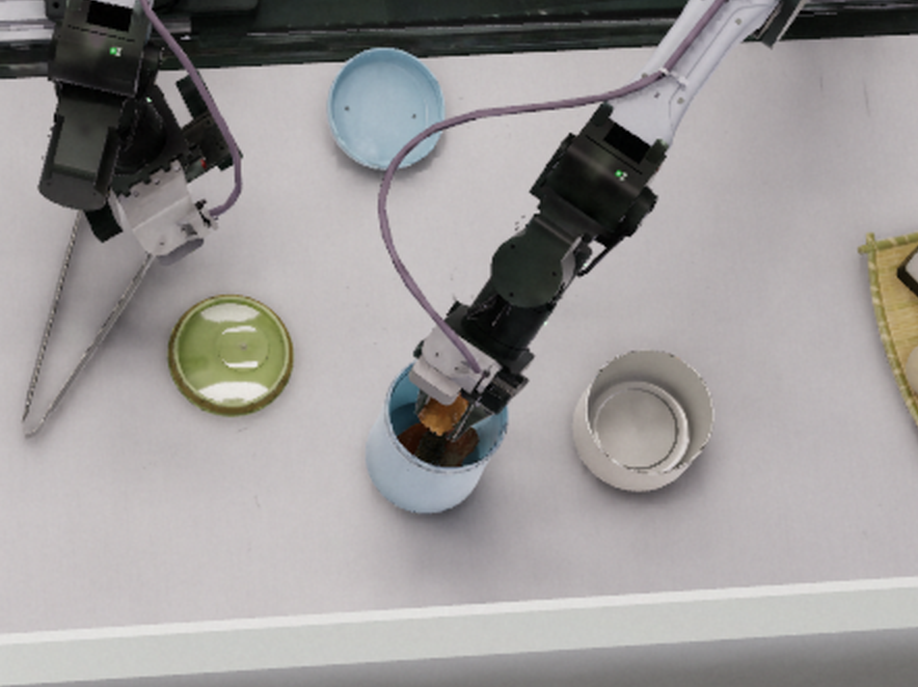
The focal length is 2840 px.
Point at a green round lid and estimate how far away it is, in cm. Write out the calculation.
Pixel: (241, 341)
Opposite edges: (168, 355), (294, 355)
Apparent size = 294 - 168 = 126 px
True size ≈ 11.3 cm
Depth = focal length * true size / apparent size = 2840 * 11.3 / 126 = 254.7 cm
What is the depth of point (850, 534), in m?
2.554
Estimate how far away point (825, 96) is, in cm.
264.9
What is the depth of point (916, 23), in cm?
268.9
